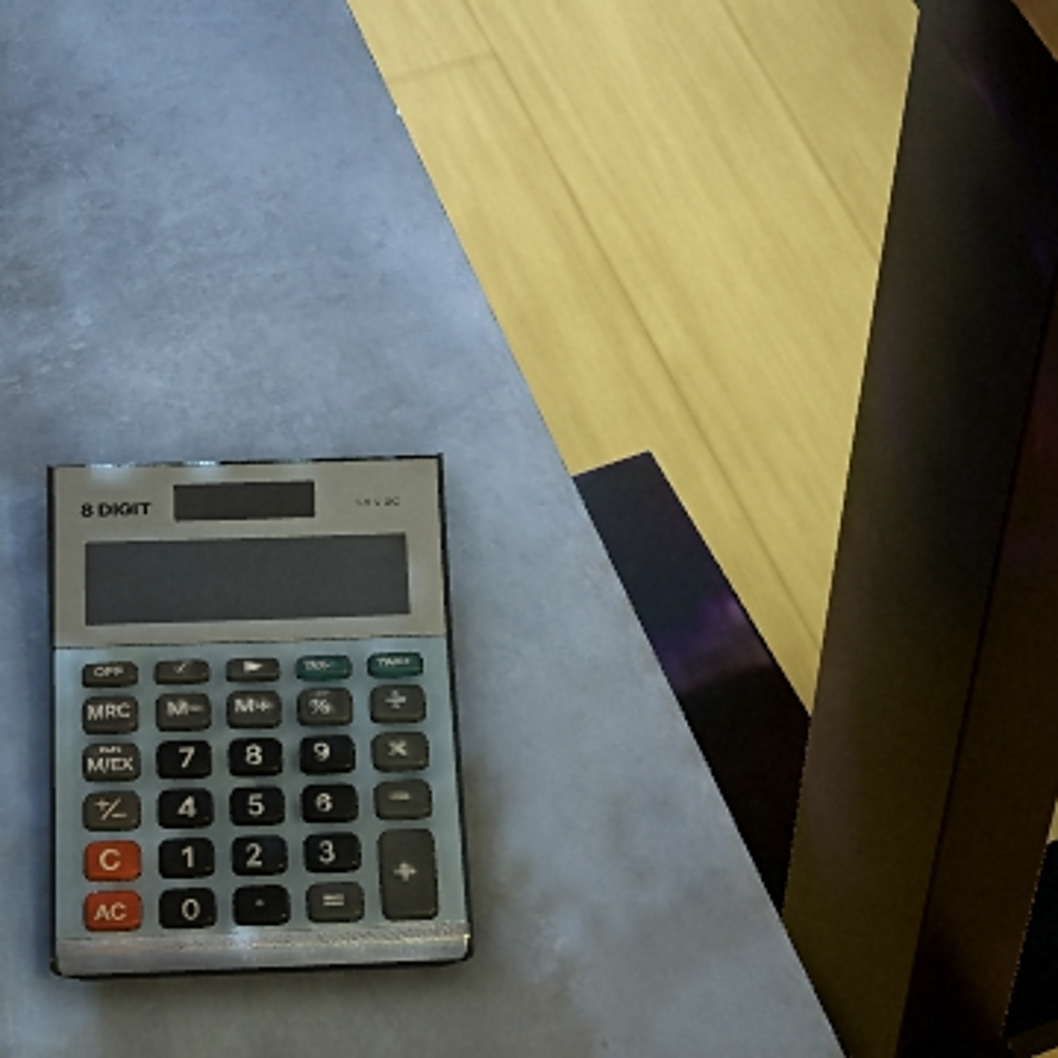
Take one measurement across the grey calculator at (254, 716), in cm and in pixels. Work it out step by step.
Actual size ≈ 10.1 cm
Edges: (50, 723), (458, 711)
Size in the image = √((458 − 50)² + (723 − 711)²) = 408 px
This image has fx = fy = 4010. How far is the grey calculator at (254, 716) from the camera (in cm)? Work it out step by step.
Distance = focal length × actual size / size in the image = 4010 × 10.1 / 408 = 99.3 cm
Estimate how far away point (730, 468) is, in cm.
202.8
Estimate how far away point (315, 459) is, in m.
1.02
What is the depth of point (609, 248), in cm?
211.7
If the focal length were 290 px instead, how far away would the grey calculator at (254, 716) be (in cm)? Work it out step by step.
Distance = focal length × actual size / size in the image = 290 × 10.1 / 408 = 7.2 cm
